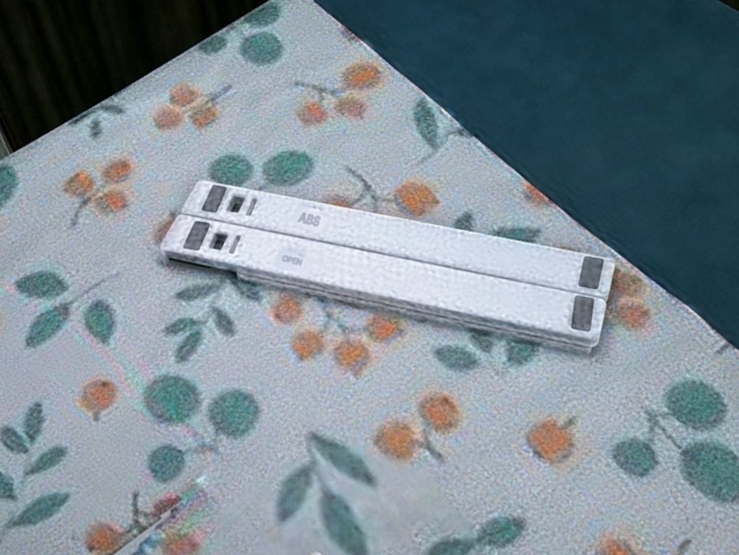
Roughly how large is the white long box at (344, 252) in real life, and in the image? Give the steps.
Physical size ≈ 26.5 cm
Opposite edges: (177, 216), (605, 308)
Apparent size = √((605 − 177)² + (308 − 216)²) = 438 px
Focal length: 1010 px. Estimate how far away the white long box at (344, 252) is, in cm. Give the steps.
Depth = focal length × physical size / apparent size = 1010 × 26.5 / 438 = 61.1 cm
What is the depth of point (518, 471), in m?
0.54
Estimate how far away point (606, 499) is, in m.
0.52
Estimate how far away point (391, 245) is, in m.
0.61
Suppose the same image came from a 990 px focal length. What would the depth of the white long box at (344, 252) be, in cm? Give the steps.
Depth = focal length × physical size / apparent size = 990 × 26.5 / 438 = 59.9 cm
